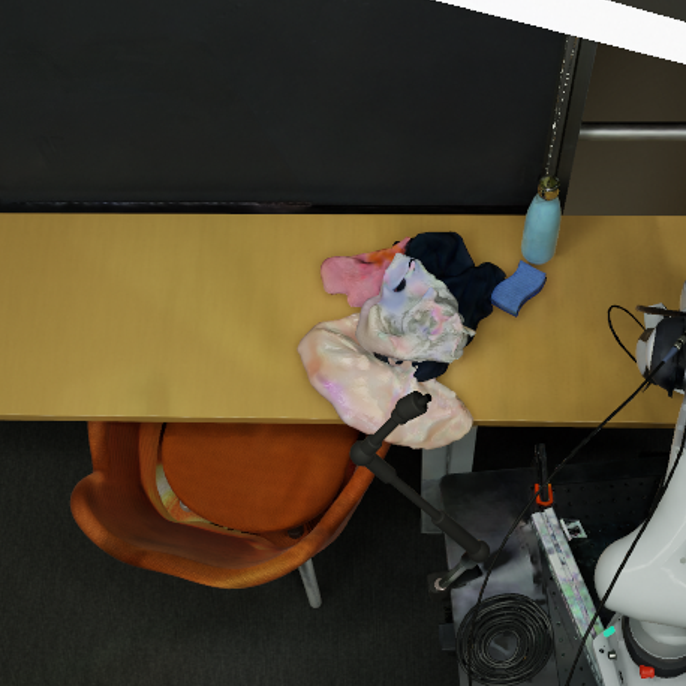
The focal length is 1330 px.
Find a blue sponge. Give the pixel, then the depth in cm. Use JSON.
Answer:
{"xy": [523, 285], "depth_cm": 264.2}

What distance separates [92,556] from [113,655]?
251 millimetres

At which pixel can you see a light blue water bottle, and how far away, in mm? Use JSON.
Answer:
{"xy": [536, 247], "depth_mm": 2614}

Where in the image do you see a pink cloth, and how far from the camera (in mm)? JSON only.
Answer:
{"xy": [343, 277], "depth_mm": 2678}

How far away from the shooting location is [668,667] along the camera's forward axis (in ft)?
6.476

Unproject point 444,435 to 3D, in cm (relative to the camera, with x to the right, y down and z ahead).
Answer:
(19.4, 17.7, 255.0)

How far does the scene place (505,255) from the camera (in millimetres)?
2699

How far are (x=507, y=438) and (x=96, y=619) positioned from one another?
3.597 feet

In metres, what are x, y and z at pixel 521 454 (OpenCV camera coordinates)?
(0.446, 0.278, 3.304)

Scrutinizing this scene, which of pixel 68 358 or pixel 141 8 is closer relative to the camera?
pixel 141 8

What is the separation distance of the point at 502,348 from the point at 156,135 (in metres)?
0.800

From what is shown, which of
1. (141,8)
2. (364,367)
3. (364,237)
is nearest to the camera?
(141,8)

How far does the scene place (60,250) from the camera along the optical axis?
108.34 inches

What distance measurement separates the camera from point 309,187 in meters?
2.768

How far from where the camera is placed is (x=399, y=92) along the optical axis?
2.450 metres

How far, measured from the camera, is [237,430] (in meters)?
2.884

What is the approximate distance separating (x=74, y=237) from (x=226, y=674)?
1093 millimetres

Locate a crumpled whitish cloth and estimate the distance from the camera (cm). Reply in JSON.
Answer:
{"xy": [415, 328], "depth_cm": 252.9}

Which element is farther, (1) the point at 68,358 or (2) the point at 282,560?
(1) the point at 68,358

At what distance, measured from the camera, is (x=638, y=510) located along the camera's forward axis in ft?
7.465

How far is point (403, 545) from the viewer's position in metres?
3.218
